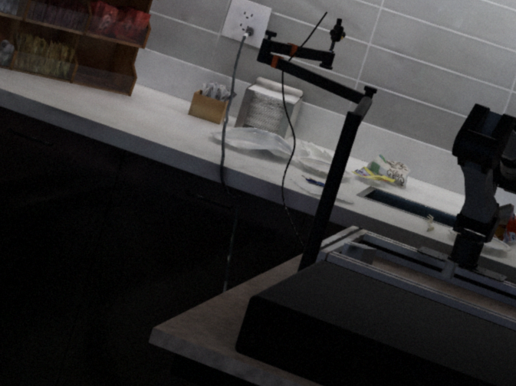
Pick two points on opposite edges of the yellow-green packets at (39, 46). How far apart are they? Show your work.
Actual span ≈ 15.2 cm
Edge pixels: (16, 40), (72, 56)
Apparent span = √((72 - 16)² + (56 - 40)²) = 58 px
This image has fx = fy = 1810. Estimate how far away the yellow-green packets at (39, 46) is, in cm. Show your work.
Distance = focal length · actual span / apparent span = 1810 · 15.2 / 58 = 474.3 cm
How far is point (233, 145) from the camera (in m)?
4.42
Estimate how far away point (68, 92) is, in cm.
451.1
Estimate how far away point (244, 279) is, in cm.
423.2
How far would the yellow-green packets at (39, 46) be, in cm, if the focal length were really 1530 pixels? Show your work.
Distance = focal length · actual span / apparent span = 1530 · 15.2 / 58 = 401.0 cm
